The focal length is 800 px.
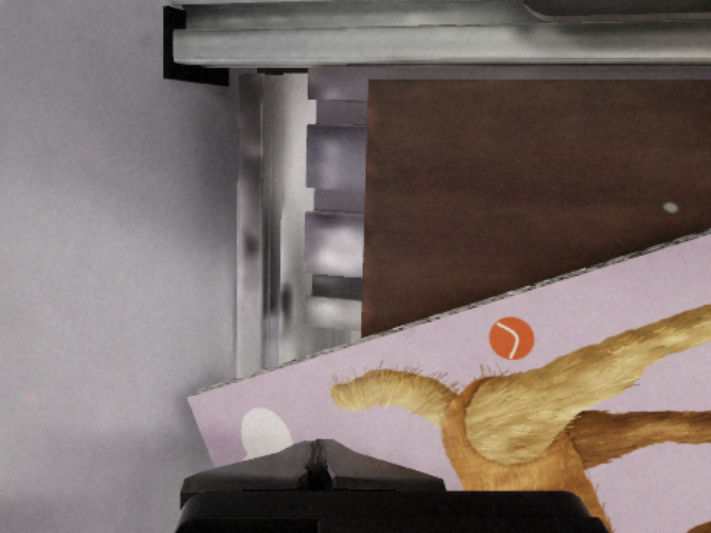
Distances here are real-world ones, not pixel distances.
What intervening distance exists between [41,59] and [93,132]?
1.15 inches

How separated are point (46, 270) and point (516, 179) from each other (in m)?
0.138

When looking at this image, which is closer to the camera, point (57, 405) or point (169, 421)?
point (57, 405)

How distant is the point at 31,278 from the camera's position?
8.25 inches

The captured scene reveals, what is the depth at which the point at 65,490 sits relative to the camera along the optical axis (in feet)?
0.762

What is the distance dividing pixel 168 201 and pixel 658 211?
0.158m

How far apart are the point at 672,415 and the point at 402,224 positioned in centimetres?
9.6

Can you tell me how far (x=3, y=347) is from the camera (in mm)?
202

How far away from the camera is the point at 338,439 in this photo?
0.261 metres

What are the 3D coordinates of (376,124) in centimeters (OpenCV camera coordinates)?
(0.7, -4.5, 25.0)

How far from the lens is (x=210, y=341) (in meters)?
0.315

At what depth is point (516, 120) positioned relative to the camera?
23.8 centimetres

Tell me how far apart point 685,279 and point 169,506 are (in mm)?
194

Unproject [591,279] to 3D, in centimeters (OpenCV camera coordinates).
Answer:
(6.7, 0.4, 22.9)

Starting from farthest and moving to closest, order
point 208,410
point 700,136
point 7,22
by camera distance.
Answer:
point 208,410 > point 700,136 > point 7,22

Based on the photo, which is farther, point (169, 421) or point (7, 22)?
point (169, 421)

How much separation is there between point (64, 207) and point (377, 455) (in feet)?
0.404

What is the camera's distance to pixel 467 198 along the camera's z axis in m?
0.246

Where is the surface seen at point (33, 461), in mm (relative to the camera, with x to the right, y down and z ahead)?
(-88, 53, 217)

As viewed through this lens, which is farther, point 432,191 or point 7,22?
point 432,191

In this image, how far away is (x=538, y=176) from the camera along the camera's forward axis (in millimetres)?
239

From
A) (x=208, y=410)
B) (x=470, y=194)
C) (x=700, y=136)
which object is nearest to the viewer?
(x=700, y=136)

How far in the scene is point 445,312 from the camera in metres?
0.252
